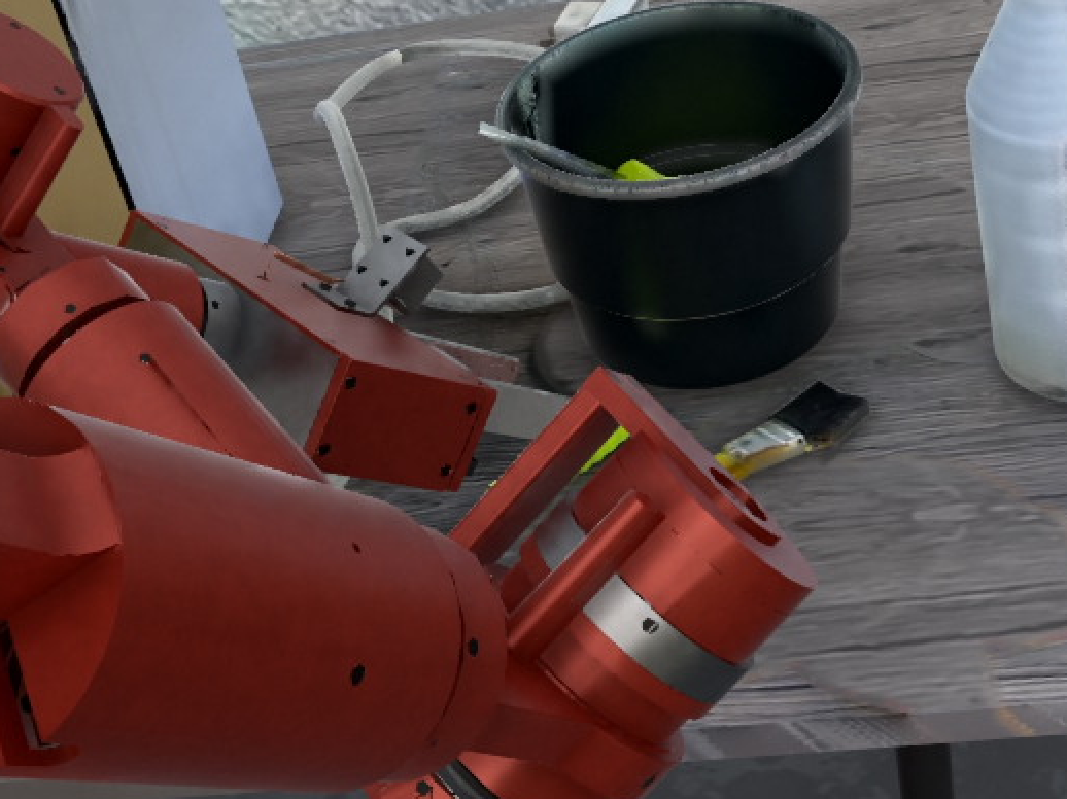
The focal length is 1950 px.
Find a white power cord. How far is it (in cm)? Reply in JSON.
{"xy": [345, 151], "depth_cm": 96.1}
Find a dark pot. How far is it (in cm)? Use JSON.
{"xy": [744, 219], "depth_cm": 84.6}
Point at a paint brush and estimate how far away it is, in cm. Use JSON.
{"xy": [810, 425], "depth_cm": 86.5}
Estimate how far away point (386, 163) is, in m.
1.15
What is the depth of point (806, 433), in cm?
86.1
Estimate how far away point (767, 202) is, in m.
0.84
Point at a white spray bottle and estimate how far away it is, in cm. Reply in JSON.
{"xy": [1057, 77], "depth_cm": 77.1}
